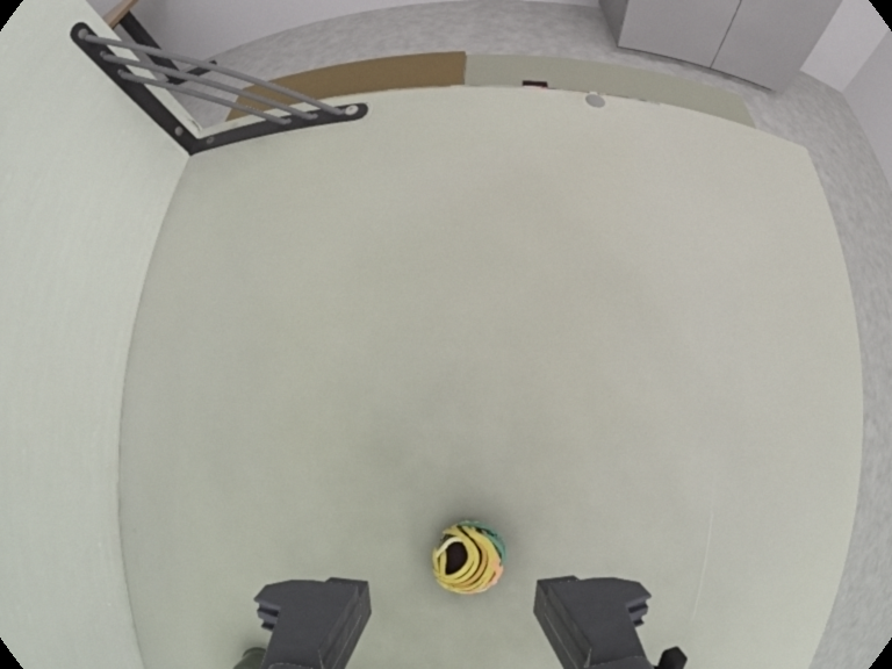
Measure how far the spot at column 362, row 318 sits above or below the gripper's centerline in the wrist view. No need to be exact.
up: 4 in

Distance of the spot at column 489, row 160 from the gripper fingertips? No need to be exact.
approximately 9 in

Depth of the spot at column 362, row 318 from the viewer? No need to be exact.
approximately 8 in

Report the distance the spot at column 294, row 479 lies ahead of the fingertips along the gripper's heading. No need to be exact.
approximately 3 in

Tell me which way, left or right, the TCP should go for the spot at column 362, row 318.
left

